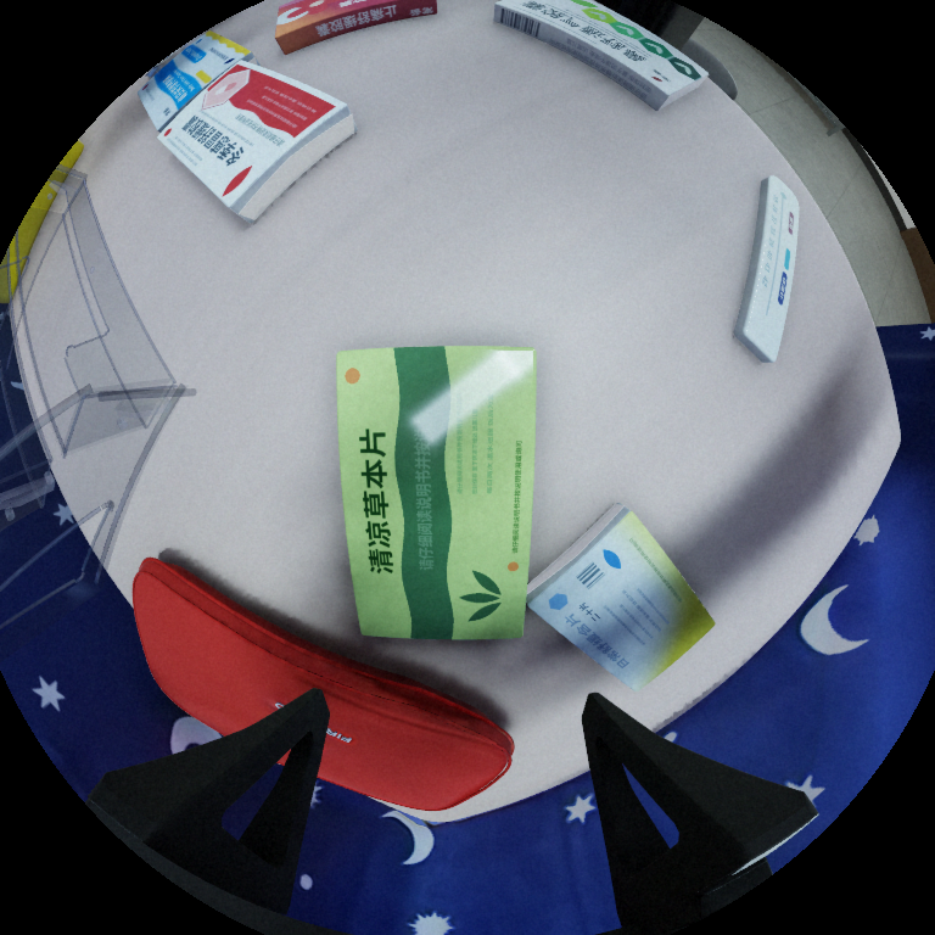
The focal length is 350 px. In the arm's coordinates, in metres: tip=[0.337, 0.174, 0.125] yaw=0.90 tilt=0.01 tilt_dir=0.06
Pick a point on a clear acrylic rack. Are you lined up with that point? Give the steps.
Clear acrylic rack: at (91, 353)
Going straight down, the gripper lands at: (456, 621)
Gap right in the picture: about -0.163 m
Gap up in the picture: about 0.126 m
Picture right, in the arm's axes = (cos(yaw), sin(yaw)) = (cos(0.90), sin(0.90)) = (0.622, 0.783)
Picture up, in the arm's axes = (-sin(yaw), cos(yaw)) = (-0.783, 0.622)
Move = gap right * picture right + gap up * picture up = -0.163 * (0.622, 0.783) + 0.126 * (-0.783, 0.622) = (-0.200, -0.049) m
Goal = tip + move = (0.337, 0.174) + (-0.200, -0.049) = (0.137, 0.125) m
Length of the move = sqrt((-0.200)^2 + (-0.049)^2) = 0.206 m
Lined up (within 0.02 m)? 0.206 >= 0.02, so no
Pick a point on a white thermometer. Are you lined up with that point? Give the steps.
White thermometer: at (776, 216)
Going straight down, the gripper lands at: (456, 621)
Gap right in the picture: about 0.188 m
Gap up in the picture: about 0.220 m
Picture right, in the arm's axes = (cos(yaw), sin(yaw)) = (cos(0.90), sin(0.90)) = (0.622, 0.783)
Picture up, in the arm's axes = (-sin(yaw), cos(yaw)) = (-0.783, 0.622)
Move = gap right * picture right + gap up * picture up = 0.188 * (0.622, 0.783) + 0.220 * (-0.783, 0.622) = (-0.055, 0.284) m
Goal = tip + move = (0.337, 0.174) + (-0.055, 0.284) = (0.282, 0.458) m
Length of the move = sqrt((-0.055)^2 + 0.284^2) = 0.289 m
Lined up (within 0.02 m)? 0.289 >= 0.02, so no
